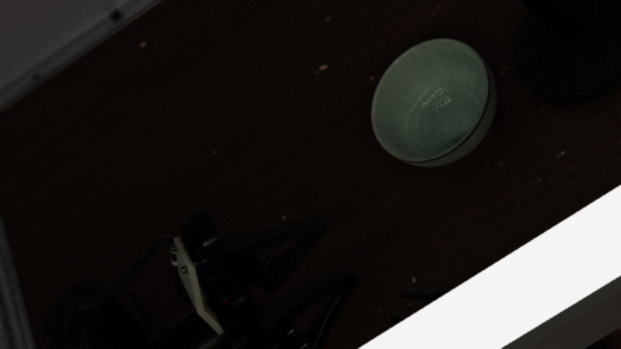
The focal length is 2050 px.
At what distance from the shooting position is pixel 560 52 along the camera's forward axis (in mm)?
1679

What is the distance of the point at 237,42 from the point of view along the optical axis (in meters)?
1.896

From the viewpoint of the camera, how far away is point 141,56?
1.955 m

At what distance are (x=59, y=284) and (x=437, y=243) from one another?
1.306ft

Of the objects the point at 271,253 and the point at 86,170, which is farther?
the point at 86,170

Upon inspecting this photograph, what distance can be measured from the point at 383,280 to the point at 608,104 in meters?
0.238

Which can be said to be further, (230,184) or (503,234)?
(230,184)

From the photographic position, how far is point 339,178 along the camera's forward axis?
177.7cm

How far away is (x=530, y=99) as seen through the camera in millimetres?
1702

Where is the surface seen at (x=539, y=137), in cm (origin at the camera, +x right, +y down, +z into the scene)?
(18.8, -3.0, 168.3)

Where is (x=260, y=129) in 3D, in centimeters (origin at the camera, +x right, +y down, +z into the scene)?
(-4.5, -4.0, 184.4)

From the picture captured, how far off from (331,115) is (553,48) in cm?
22.5

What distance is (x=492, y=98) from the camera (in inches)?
65.32

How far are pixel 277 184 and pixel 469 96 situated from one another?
20.0cm

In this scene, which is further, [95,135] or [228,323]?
[95,135]

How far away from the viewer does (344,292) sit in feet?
5.048

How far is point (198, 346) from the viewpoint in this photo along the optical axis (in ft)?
5.074
